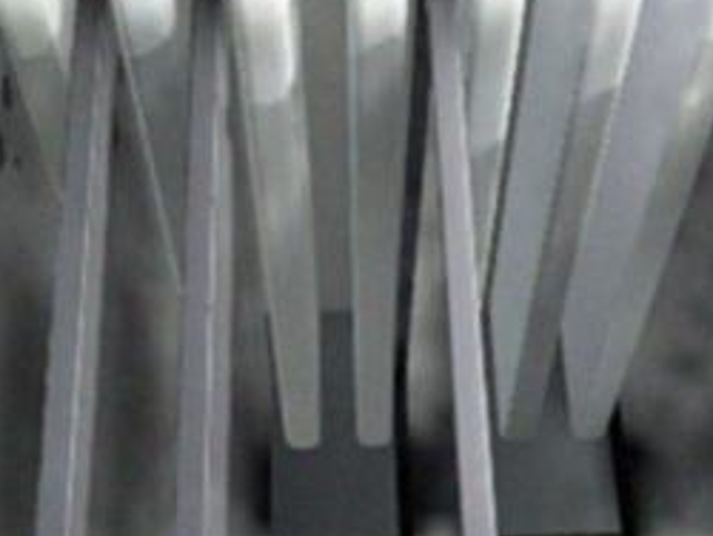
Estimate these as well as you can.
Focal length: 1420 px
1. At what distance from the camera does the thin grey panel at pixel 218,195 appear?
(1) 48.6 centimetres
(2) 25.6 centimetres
2
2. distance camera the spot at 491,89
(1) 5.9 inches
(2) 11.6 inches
2
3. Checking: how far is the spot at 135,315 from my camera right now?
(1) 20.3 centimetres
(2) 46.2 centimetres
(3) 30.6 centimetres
3
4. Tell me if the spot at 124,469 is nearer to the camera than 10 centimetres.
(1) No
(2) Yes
1
